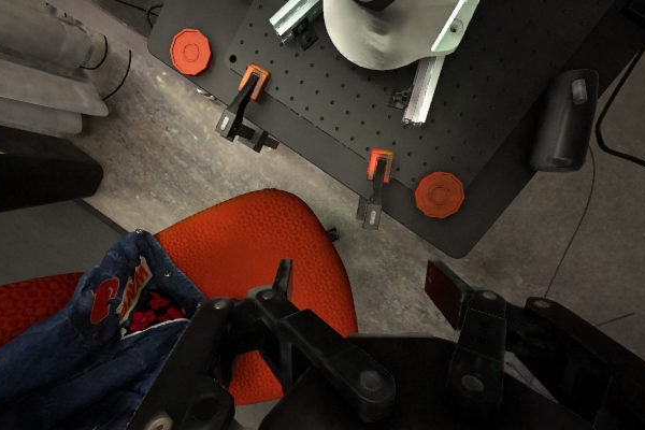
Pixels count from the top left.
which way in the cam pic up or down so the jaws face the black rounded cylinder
up

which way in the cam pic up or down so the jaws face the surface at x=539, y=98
up

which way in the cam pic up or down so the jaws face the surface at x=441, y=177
up

